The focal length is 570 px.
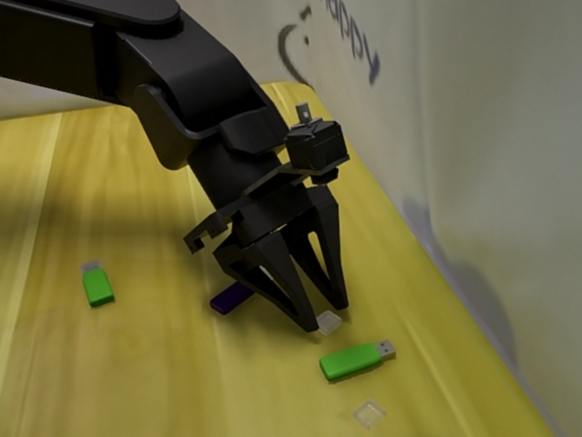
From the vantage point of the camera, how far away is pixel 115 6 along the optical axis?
1.283 feet

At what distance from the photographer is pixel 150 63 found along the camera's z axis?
0.377 metres

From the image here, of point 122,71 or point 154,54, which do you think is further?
point 122,71

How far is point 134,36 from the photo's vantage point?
1.290 feet

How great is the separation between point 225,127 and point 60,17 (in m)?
0.133

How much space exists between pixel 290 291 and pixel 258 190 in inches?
2.74

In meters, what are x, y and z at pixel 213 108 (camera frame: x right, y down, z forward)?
(-0.052, -0.073, 0.385)

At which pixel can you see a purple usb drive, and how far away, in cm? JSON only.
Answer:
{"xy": [230, 296], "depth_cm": 43.5}

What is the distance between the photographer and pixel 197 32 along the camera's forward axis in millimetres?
409

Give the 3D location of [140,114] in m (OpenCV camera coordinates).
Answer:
(-0.103, -0.071, 0.399)

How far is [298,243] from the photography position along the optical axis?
432 millimetres

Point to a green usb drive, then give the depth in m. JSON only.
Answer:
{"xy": [347, 359], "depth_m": 0.375}

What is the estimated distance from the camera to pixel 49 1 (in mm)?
386

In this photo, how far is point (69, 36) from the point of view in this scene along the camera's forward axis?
0.396 metres

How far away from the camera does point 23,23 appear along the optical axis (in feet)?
1.292

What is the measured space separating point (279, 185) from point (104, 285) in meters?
0.175

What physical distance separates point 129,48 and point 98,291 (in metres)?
0.186
